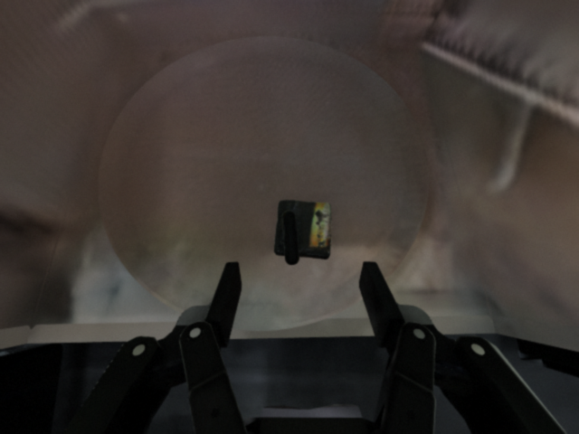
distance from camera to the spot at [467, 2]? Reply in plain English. It's 0.203 metres away.
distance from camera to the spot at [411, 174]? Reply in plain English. It's 0.203 metres away.
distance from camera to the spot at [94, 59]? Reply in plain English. It's 0.238 metres away.
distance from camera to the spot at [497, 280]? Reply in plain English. It's 0.177 metres away.
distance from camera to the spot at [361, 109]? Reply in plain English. It's 0.227 metres away.
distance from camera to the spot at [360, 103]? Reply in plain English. It's 0.229 metres away.
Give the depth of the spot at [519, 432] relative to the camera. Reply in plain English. Maybe 0.063 metres.
